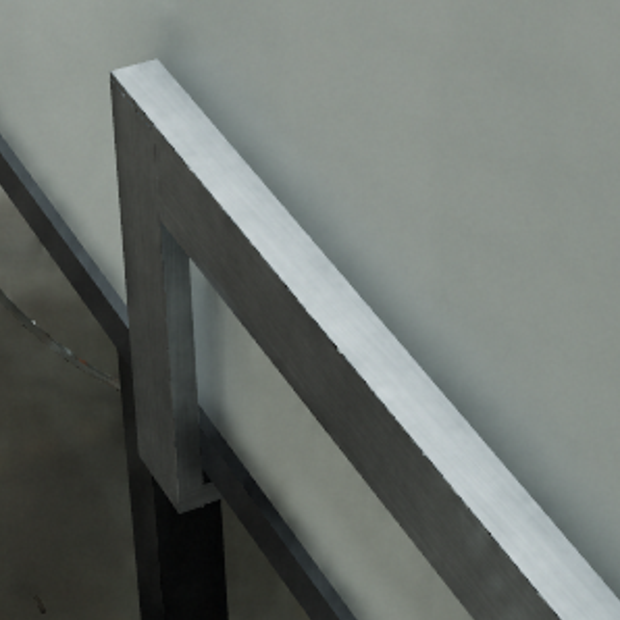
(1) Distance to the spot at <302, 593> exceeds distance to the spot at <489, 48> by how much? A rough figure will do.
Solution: 19 centimeters
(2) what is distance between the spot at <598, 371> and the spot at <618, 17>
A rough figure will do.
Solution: 8 centimeters
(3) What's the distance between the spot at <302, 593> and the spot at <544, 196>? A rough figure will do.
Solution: 22 centimeters
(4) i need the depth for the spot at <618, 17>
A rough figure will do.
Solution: 50 centimeters
